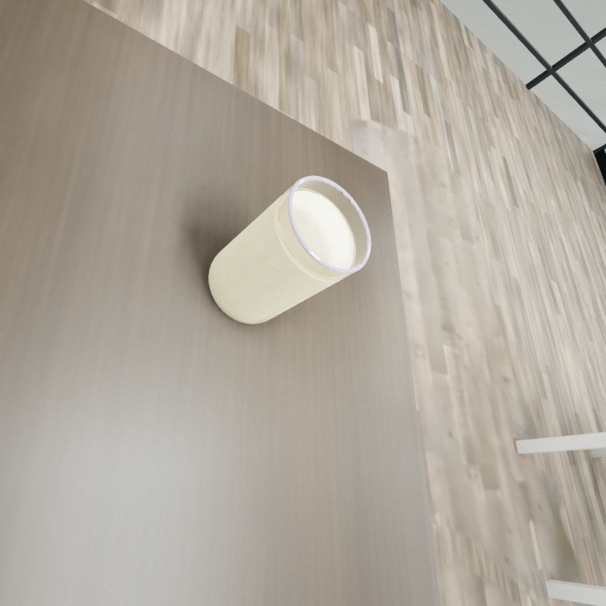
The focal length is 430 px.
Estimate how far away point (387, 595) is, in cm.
25.2
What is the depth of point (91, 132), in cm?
23.6
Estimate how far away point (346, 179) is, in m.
0.366
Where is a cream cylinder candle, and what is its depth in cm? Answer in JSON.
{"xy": [319, 237], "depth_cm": 21.0}
